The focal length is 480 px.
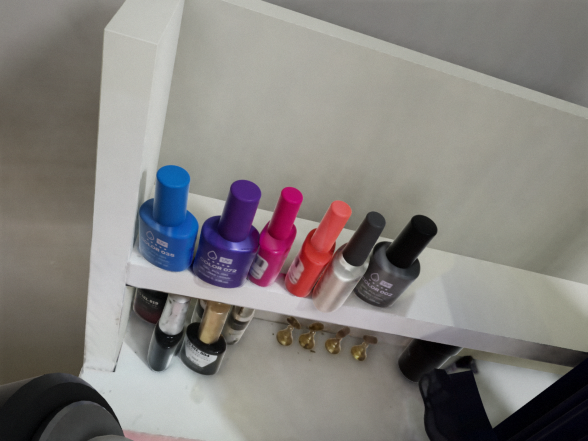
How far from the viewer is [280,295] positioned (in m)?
0.29

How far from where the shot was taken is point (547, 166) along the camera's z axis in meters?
0.31

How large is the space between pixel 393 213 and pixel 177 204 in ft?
0.55

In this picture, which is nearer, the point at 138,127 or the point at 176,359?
the point at 138,127

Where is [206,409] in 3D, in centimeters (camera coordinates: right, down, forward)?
(-6.4, 13.8, 34.8)

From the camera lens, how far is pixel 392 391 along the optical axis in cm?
41.0

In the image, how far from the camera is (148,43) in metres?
0.19

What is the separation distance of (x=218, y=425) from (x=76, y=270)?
0.22 meters

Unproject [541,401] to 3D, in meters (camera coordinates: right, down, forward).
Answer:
(0.179, 0.131, 0.345)

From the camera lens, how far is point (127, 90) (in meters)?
0.20

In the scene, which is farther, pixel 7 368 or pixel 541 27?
pixel 7 368

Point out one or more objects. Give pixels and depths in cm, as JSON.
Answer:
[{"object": "nail polish bottle", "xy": [167, 345], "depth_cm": 33.6}, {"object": "purple gel polish bottle", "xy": [210, 265], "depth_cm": 26.3}, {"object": "blue gel polish bottle", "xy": [173, 249], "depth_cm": 25.5}, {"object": "silver bottle", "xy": [329, 296], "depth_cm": 27.8}, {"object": "small gold teardrop", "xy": [330, 344], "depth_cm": 41.6}]

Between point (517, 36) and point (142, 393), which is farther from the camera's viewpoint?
point (142, 393)

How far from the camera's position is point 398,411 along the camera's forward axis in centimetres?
39.7

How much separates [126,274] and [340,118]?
156mm

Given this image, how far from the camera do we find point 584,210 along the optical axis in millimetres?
337

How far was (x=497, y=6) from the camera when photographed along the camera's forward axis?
303mm

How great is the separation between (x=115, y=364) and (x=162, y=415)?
2.07 inches
